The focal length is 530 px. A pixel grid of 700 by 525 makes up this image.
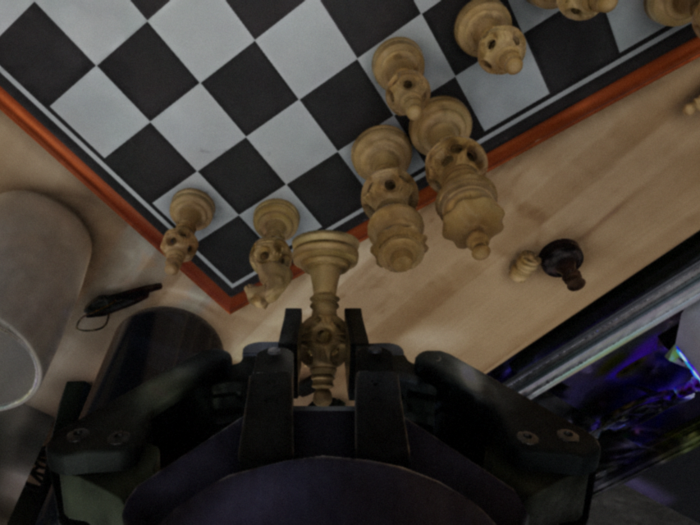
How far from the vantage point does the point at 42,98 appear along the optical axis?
0.29 m

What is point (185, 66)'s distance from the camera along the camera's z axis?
0.934 ft

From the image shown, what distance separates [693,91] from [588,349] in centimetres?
35.7

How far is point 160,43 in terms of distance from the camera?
277 mm

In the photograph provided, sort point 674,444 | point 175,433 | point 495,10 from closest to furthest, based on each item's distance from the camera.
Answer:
point 175,433, point 495,10, point 674,444

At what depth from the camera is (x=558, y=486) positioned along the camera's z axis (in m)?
0.12

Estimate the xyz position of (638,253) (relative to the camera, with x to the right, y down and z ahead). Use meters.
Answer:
(0.217, -0.006, 0.411)

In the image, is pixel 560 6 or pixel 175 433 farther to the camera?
pixel 560 6

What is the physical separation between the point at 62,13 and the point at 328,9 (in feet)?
0.45

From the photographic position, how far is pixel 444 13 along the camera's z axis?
10.89 inches

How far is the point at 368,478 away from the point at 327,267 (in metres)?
0.14

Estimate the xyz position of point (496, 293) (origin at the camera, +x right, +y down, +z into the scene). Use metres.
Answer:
(0.117, 0.025, 0.430)

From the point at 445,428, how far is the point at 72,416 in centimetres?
39.7

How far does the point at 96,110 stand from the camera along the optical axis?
0.30 m

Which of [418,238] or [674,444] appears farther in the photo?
[674,444]

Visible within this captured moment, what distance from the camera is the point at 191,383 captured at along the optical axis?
0.490ft

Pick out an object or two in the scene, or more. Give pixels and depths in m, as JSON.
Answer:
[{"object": "white queen", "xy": [391, 194], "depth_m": 0.269}, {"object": "light wooden king", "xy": [448, 141], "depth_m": 0.264}, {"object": "broken black chessman", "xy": [556, 254], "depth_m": 0.394}]

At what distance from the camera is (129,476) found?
11.9 cm
